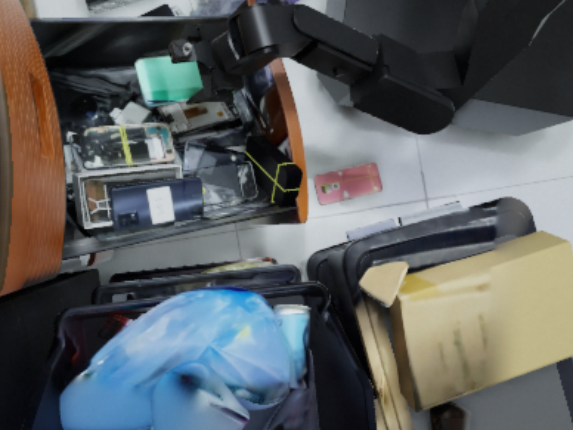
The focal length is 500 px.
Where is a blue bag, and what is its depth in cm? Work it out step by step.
Pixel: (111, 393)
Edges: (72, 379), (283, 338)
Span in the image = sqrt((283 - 72)^2 + (379 - 338)^2) = 215 px
Physical span ≈ 26.8 cm
Depth = focal length * physical span / span in the image = 500 * 26.8 / 215 = 62.3 cm
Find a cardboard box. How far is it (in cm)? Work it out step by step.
Pixel: (473, 296)
Edges: (462, 257), (506, 379)
Span in the image = sqrt((506 - 462)^2 + (379 - 257)^2) = 130 px
Physical span ≈ 16.8 cm
Depth = focal length * physical span / span in the image = 500 * 16.8 / 130 = 64.6 cm
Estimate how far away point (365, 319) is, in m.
0.712
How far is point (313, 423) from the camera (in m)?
0.692
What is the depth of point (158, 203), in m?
0.873
